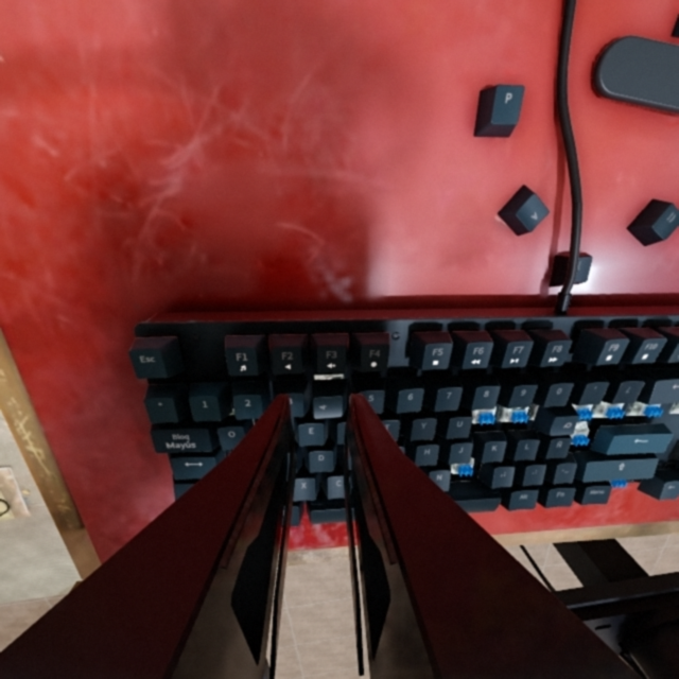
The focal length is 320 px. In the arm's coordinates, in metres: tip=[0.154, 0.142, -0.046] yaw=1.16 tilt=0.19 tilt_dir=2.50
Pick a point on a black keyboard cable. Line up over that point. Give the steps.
Black keyboard cable: at (564, 55)
Where the gripper would land: (315, 352)
Gap right in the picture ≈ 0.110 m
Gap up in the picture ≈ 0.123 m
Picture right, in the arm's axes = (cos(yaw), sin(yaw)) = (cos(1.16), sin(1.16)) = (0.399, 0.917)
Picture up, in the arm's axes = (-sin(yaw), cos(yaw)) = (-0.917, 0.399)
Move = gap right × picture right + gap up × picture up = 0.110 × (0.399, 0.917) + 0.123 × (-0.917, 0.399) = (-0.069, 0.150) m
New position = tip + move = (0.154, 0.142) + (-0.069, 0.150) = (0.085, 0.292) m
Distance to move = √((-0.069)² + 0.150²) = 0.165 m
Lined up to begin with (within 0.02 m)? 0.165 ≥ 0.02, so no
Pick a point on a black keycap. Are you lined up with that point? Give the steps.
Black keycap: at (492, 123)
Where the gripper would land: (315, 352)
Gap right in the picture ≈ 0.079 m
Gap up in the picture ≈ 0.096 m
Picture right, in the arm's axes = (cos(yaw), sin(yaw)) = (cos(1.16), sin(1.16)) = (0.399, 0.917)
Picture up, in the arm's axes = (-sin(yaw), cos(yaw)) = (-0.917, 0.399)
Move = gap right × picture right + gap up × picture up = 0.079 × (0.399, 0.917) + 0.096 × (-0.917, 0.399) = (-0.057, 0.111) m
New position = tip + move = (0.154, 0.142) + (-0.057, 0.111) = (0.097, 0.253) m
Distance to move = √((-0.057)² + 0.111²) = 0.125 m
Lined up (within 0.02 m)? 0.125 ≥ 0.02, so no
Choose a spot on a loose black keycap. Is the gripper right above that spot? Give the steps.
Loose black keycap: at (525, 205)
Where the gripper would land: (315, 352)
Gap right in the picture ≈ 0.105 m
Gap up in the picture ≈ 0.063 m
Picture right, in the arm's axes = (cos(yaw), sin(yaw)) = (cos(1.16), sin(1.16)) = (0.399, 0.917)
Picture up, in the arm's axes = (-sin(yaw), cos(yaw)) = (-0.917, 0.399)
Move = gap right × picture right + gap up × picture up = 0.105 × (0.399, 0.917) + 0.063 × (-0.917, 0.399) = (-0.016, 0.121) m
New position = tip + move = (0.154, 0.142) + (-0.016, 0.121) = (0.138, 0.263) m
Distance to move = √((-0.016)² + 0.121²) = 0.122 m
Lined up (within 0.02 m)? 0.122 ≥ 0.02, so no
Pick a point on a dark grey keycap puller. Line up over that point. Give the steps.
Dark grey keycap puller: at (613, 73)
Where the gripper would land: (315, 352)
Gap right in the picture ≈ 0.134 m
Gap up in the picture ≈ 0.117 m
Picture right, in the arm's axes = (cos(yaw), sin(yaw)) = (cos(1.16), sin(1.16)) = (0.399, 0.917)
Picture up, in the arm's axes = (-sin(yaw), cos(yaw)) = (-0.917, 0.399)
Move = gap right × picture right + gap up × picture up = 0.134 × (0.399, 0.917) + 0.117 × (-0.917, 0.399) = (-0.054, 0.170) m
New position = tip + move = (0.154, 0.142) + (-0.054, 0.170) = (0.100, 0.312) m
Distance to move = √((-0.054)² + 0.170²) = 0.178 m
Lined up to begin with (within 0.02 m)? 0.178 ≥ 0.02, so no
